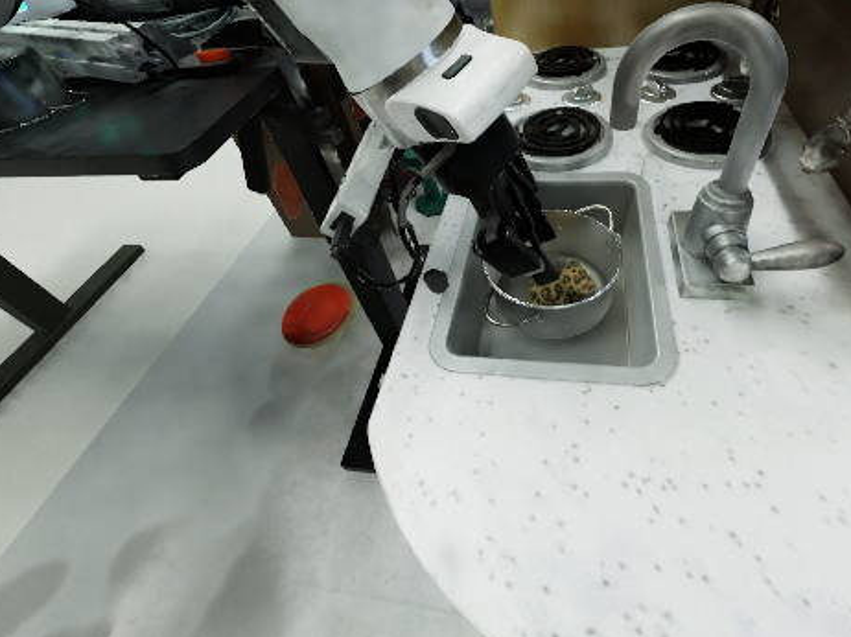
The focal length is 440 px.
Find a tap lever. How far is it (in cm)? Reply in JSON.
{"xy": [739, 262], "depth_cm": 30.4}
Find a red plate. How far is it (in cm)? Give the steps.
Location: (321, 310)
Edge pixels: (289, 340), (342, 287)
Apparent span = sqrt((342 - 289)^2 + (340 - 287)^2) = 75 px
True span ≈ 17.9 cm
Distance from the camera = focal length * true span / apparent span = 440 * 17.9 / 75 = 105.0 cm
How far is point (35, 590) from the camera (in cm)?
78.4
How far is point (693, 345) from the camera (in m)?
0.321
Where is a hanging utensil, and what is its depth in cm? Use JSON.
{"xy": [827, 157], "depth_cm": 34.3}
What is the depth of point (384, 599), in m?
0.709
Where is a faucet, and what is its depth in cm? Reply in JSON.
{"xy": [667, 35], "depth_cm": 26.1}
